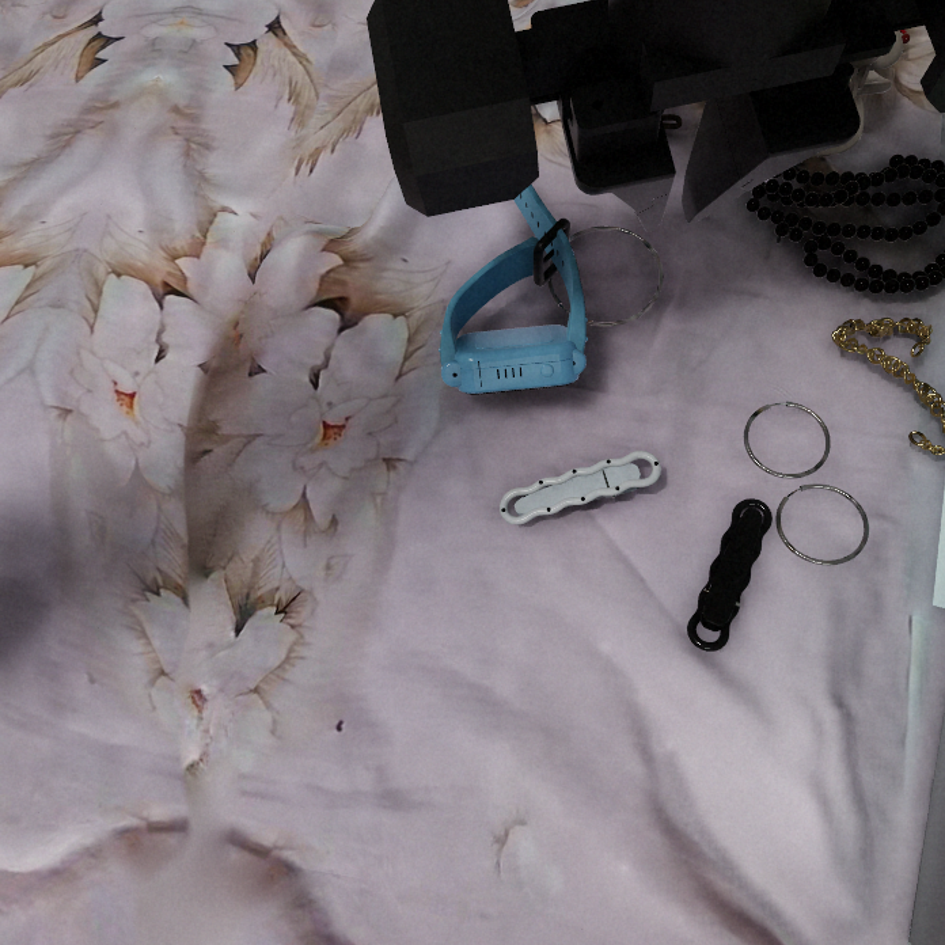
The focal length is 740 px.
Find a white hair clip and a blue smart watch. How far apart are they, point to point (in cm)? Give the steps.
White hair clip: at (600, 474), depth ≈ 28.1 cm
Blue smart watch: at (541, 367), depth ≈ 27.3 cm
Offset across the image ≈ 4.6 cm
Depth offset = 28.1 - 27.3 = 0.8 cm
Total distance = sqrt(offset across the image^2 + depth offset^2) = sqrt(4.6^2 + 0.8^2) = 4.7 cm
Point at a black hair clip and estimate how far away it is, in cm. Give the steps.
Pixel: (725, 610)
Opposite edges: (710, 567), (749, 582)
Size in pixels = sqrt((749 - 710)^2 + (582 - 567)^2) = 42 px
True size ≈ 1.5 cm
Depth = focal length * true size / size in pixels = 740 * 1.5 / 42 = 26.4 cm
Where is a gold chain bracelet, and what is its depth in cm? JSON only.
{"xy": [925, 331], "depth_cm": 29.1}
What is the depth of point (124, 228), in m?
0.34
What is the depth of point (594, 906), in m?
0.23
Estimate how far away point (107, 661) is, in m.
0.28
